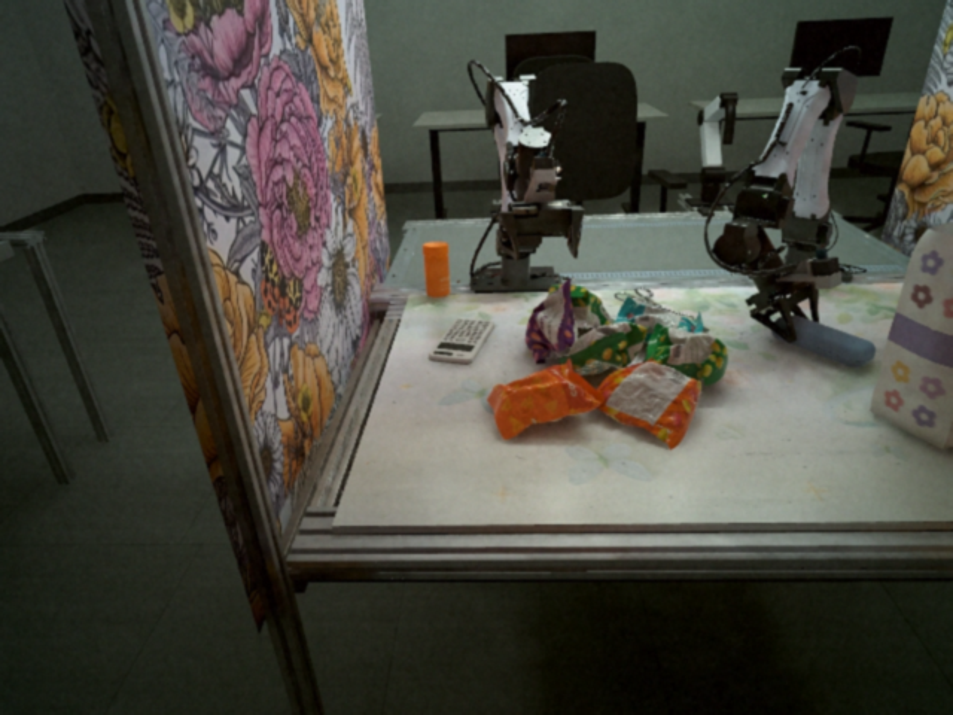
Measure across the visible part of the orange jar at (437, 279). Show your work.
True span ≈ 8.7 cm
Opposite edges: (437, 256), (437, 297)
Apparent span = 297 - 256 = 41 px
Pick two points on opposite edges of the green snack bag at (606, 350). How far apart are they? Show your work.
True span ≈ 6.5 cm
Opposite edges: (602, 326), (610, 367)
Apparent span = sqrt((610 - 602)^2 + (367 - 326)^2) = 42 px
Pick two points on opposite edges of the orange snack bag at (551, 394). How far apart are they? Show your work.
True span ≈ 14.6 cm
Opposite edges: (494, 415), (587, 382)
Apparent span = sqrt((587 - 494)^2 + (415 - 382)^2) = 99 px
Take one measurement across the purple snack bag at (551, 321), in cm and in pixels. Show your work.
True span ≈ 8.3 cm
Opposite edges: (527, 325), (574, 318)
Apparent span = sqrt((574 - 527)^2 + (325 - 318)^2) = 48 px
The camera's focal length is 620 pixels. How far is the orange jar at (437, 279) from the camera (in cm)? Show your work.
Depth = focal length * true span / apparent span = 620 * 8.7 / 41 = 131.6 cm
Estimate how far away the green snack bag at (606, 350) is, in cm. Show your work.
Depth = focal length * true span / apparent span = 620 * 6.5 / 42 = 96.0 cm
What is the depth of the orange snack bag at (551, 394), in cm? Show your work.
Depth = focal length * true span / apparent span = 620 * 14.6 / 99 = 91.4 cm
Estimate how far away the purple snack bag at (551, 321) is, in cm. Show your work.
Depth = focal length * true span / apparent span = 620 * 8.3 / 48 = 107.2 cm
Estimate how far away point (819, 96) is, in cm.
104.8
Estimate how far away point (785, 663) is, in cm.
137.7
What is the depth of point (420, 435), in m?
0.885
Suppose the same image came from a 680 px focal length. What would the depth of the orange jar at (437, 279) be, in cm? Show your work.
Depth = focal length * true span / apparent span = 680 * 8.7 / 41 = 144.3 cm
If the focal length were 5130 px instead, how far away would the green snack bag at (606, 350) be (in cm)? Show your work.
Depth = focal length * true span / apparent span = 5130 * 6.5 / 42 = 793.9 cm
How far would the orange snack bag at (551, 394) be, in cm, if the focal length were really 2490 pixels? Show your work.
Depth = focal length * true span / apparent span = 2490 * 14.6 / 99 = 367.2 cm
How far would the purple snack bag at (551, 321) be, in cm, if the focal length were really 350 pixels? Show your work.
Depth = focal length * true span / apparent span = 350 * 8.3 / 48 = 60.5 cm
